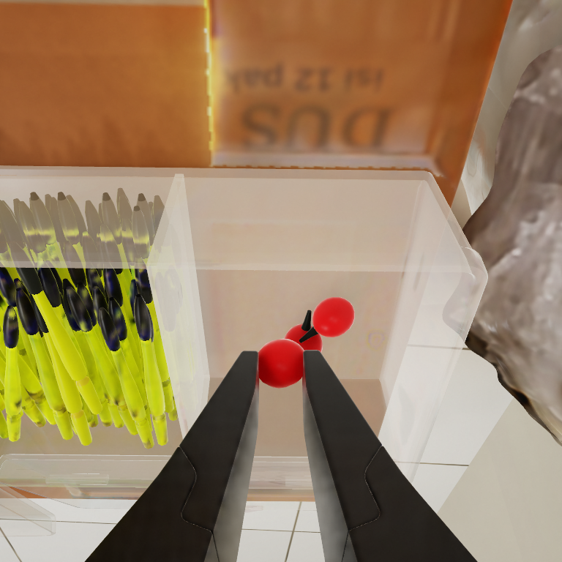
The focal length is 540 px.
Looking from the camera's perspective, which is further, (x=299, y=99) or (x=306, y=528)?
(x=306, y=528)

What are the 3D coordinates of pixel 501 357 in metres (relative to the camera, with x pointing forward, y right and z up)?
(0.212, 0.087, -0.030)

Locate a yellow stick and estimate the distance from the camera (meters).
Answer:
(160,419), 0.152 meters

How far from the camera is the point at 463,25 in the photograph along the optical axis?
4.27 inches

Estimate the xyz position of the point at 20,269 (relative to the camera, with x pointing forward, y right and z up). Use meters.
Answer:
(0.116, -0.056, 0.002)

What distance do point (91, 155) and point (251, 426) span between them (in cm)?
7.4

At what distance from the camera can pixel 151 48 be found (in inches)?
4.40

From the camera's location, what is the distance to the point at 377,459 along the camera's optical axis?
94 millimetres

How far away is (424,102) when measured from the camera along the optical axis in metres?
0.119

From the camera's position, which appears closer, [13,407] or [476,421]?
[13,407]

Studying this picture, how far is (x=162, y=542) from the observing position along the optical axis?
0.079m

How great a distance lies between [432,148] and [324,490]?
3.17 inches

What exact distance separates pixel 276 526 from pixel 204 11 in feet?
3.732

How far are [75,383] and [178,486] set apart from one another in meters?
0.069

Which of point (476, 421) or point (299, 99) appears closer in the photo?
point (299, 99)

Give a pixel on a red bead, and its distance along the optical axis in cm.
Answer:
(279,374), 12.7 cm

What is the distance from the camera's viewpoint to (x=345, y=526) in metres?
0.083

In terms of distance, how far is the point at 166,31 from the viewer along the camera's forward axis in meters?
0.109

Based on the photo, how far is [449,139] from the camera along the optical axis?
0.126m
